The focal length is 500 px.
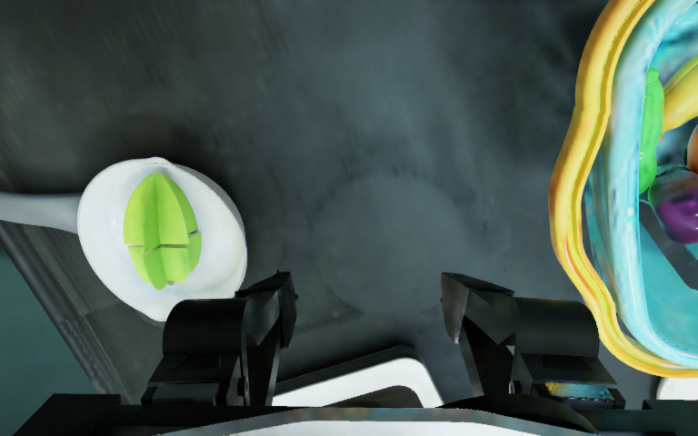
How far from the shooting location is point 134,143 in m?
0.338

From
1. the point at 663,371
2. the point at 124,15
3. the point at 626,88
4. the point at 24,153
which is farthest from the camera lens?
the point at 24,153

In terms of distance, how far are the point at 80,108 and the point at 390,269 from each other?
0.239m

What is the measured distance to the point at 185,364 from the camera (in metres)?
0.122

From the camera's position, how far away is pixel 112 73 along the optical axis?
0.320m

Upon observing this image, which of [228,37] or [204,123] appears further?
[204,123]

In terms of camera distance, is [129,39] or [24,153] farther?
[24,153]

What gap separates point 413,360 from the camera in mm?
355

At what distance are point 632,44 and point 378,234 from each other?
0.208 meters

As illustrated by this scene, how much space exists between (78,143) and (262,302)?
0.833 ft

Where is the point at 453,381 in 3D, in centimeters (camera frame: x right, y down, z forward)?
(8.5, 13.2, 40.2)

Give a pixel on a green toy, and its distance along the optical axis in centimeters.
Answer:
(165, 218), 32.2 centimeters

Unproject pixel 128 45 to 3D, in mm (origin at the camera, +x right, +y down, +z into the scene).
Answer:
(-138, -108, 312)

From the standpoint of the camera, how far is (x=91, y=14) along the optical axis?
306mm

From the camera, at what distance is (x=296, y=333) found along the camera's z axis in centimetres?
39.4

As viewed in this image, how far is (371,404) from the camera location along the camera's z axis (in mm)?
373

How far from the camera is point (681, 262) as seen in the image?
346 millimetres

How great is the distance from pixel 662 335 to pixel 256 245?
253 mm
